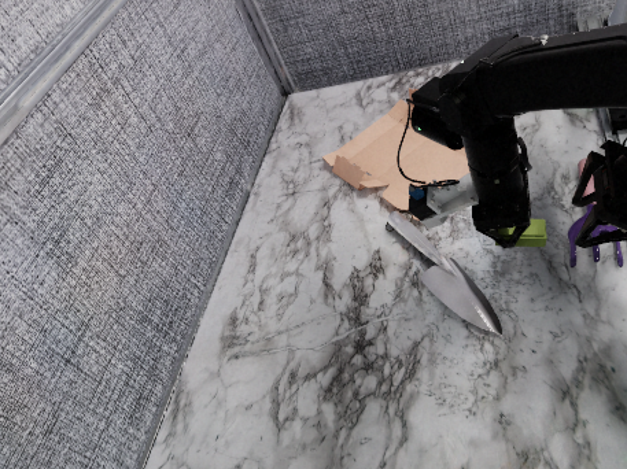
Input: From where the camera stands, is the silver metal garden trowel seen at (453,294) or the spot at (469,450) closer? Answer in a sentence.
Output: The spot at (469,450) is nearer the lens.
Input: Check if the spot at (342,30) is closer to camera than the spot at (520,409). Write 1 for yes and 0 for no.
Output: 0
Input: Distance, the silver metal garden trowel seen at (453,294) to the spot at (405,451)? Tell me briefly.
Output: roughly 24.0 cm
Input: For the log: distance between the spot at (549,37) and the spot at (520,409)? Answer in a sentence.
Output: My estimate is 45.1 cm.
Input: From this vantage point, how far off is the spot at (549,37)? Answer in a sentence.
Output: It's about 45.0 cm away.
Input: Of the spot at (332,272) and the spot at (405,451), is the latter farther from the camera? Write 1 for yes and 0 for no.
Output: 0
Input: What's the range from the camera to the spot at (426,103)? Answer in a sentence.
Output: The spot at (426,103) sits about 61.1 cm away.
